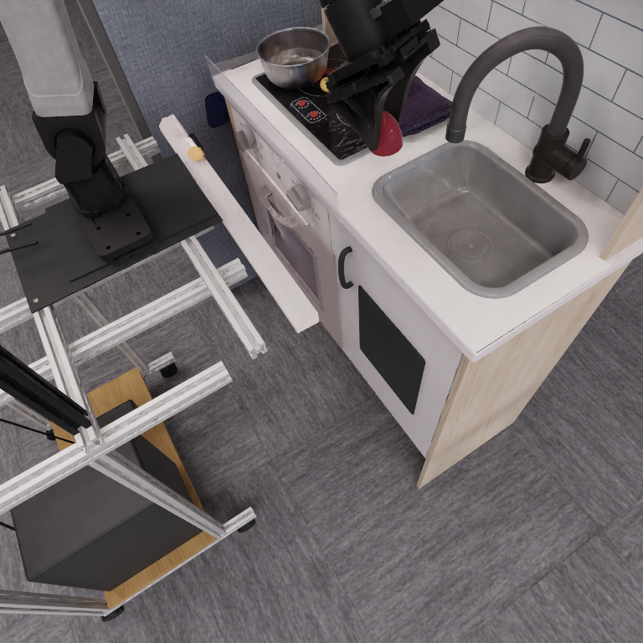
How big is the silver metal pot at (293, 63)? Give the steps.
Real size: about 11.0 cm
Edge pixels: (257, 57), (327, 57)
Size in pixels = 327 - 257 = 70 px
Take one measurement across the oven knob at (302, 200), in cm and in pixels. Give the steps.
Real size: about 4.1 cm
Edge pixels: (292, 186), (308, 209)
Size in pixels = sqrt((308 - 292)^2 + (209 - 186)^2) = 28 px
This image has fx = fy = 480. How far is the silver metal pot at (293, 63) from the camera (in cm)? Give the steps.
Distance from the camera = focal length * real size / size in pixels = 480 * 11.0 / 70 = 75.4 cm
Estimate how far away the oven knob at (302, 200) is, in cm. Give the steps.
Distance from the camera = focal length * real size / size in pixels = 480 * 4.1 / 28 = 70.3 cm
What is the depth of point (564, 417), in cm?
110.1
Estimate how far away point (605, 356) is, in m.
1.175
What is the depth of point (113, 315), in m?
1.363
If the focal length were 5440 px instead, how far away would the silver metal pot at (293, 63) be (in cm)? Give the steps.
Distance from the camera = focal length * real size / size in pixels = 5440 * 11.0 / 70 = 854.9 cm
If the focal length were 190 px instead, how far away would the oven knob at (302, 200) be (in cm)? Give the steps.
Distance from the camera = focal length * real size / size in pixels = 190 * 4.1 / 28 = 27.8 cm
